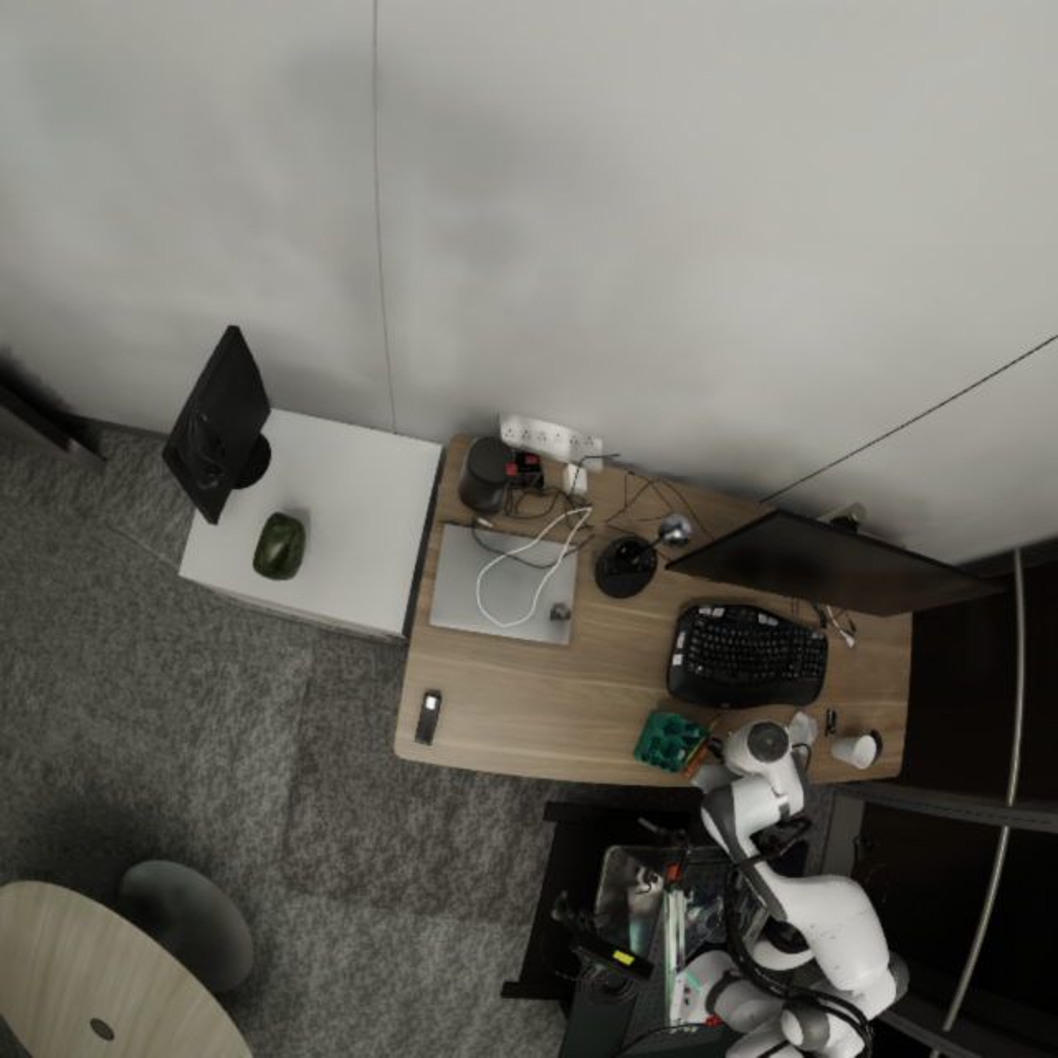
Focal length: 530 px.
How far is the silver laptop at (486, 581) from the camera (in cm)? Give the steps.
Actual span ~ 30.3 cm
Endpoints: (436, 573), (573, 596)
Span in the image = sqrt((573 - 436)**2 + (596 - 573)**2) = 139 px
Depth = focal length * actual span / span in the image = 530 * 30.3 / 139 = 115.5 cm
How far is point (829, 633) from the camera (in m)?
1.302
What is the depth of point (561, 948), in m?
1.569
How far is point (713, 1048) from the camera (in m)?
0.934
